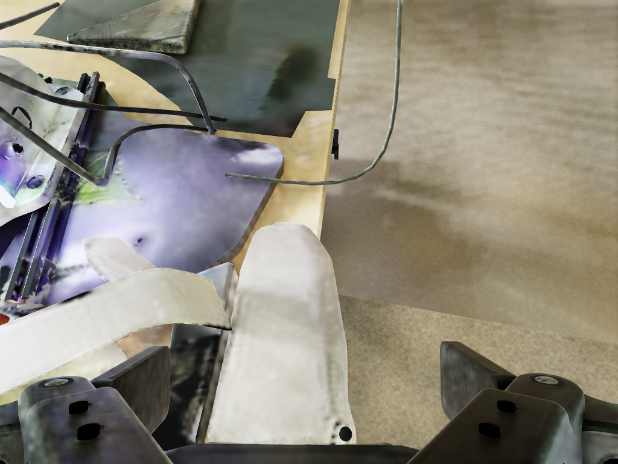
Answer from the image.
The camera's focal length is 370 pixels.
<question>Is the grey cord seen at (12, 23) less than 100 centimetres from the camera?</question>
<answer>Yes.</answer>
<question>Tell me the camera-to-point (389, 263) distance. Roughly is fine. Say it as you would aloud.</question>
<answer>One hundred fifteen centimetres.</answer>
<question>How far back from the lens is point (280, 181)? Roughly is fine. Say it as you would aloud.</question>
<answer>Thirty-six centimetres.</answer>
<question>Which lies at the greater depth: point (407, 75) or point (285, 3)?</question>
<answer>Point (407, 75).</answer>
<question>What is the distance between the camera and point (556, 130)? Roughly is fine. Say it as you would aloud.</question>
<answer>One hundred forty-two centimetres.</answer>
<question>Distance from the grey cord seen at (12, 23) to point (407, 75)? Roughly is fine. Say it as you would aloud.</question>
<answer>One hundred fifty-one centimetres.</answer>
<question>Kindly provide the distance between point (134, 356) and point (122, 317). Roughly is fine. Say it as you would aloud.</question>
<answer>Eight centimetres.</answer>
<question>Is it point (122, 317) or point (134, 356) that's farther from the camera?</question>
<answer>Point (122, 317).</answer>
